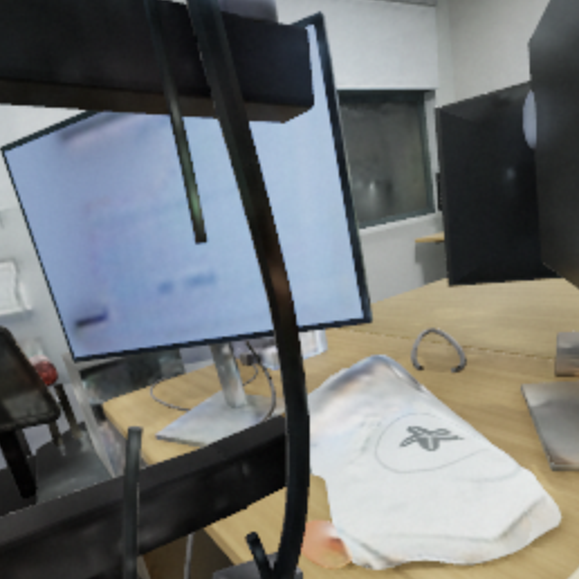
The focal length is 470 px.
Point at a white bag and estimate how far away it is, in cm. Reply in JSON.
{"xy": [423, 476], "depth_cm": 48.7}
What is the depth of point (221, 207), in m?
0.64
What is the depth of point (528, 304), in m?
1.23
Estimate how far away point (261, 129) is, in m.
0.59
